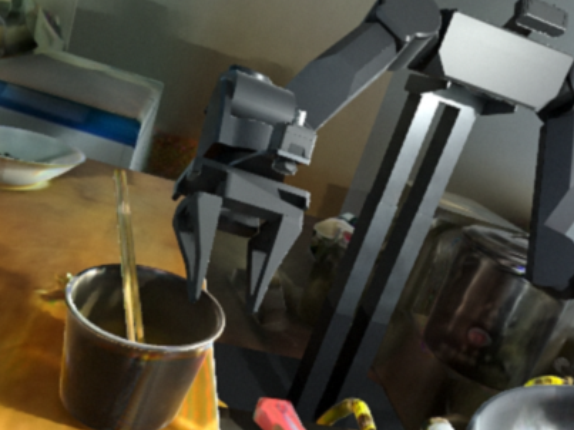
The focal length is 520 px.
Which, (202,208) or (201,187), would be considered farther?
(201,187)

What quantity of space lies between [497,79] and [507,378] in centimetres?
120.9

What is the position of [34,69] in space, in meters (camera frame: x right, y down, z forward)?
(-0.877, -0.508, 1.757)

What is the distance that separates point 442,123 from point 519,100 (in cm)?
20.5

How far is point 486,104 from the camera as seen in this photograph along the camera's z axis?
3.662 ft

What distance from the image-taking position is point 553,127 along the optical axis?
1.018 m

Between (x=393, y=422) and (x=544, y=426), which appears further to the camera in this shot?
(x=393, y=422)

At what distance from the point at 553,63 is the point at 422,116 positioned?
0.256 meters

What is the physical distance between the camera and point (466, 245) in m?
1.885

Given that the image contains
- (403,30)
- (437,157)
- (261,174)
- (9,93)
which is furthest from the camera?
(9,93)

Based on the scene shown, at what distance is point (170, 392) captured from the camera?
37.8cm

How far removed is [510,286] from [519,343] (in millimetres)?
199

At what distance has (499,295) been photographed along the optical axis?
1755 millimetres

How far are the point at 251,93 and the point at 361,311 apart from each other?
96.5 centimetres

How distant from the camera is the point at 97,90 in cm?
176.8

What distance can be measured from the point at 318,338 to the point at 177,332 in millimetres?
868

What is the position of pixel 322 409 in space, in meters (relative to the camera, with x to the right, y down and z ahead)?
(0.092, 0.513, 1.383)

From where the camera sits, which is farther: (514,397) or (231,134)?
(231,134)

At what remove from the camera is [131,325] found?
0.415 metres

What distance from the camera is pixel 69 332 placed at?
0.368 meters

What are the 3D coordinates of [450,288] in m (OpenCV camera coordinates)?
(0.590, 0.264, 1.901)

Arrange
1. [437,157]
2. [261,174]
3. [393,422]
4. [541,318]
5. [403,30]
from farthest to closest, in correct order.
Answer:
[541,318]
[393,422]
[437,157]
[403,30]
[261,174]

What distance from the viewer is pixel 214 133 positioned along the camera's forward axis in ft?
1.365
